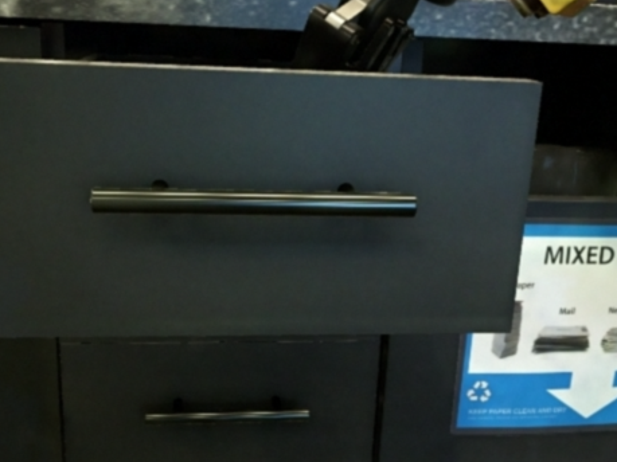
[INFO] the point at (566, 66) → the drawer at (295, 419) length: 880 mm
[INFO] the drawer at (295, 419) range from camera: 757 mm
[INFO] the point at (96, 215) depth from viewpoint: 409 mm
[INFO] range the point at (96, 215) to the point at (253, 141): 88 mm
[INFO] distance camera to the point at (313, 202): 383 mm
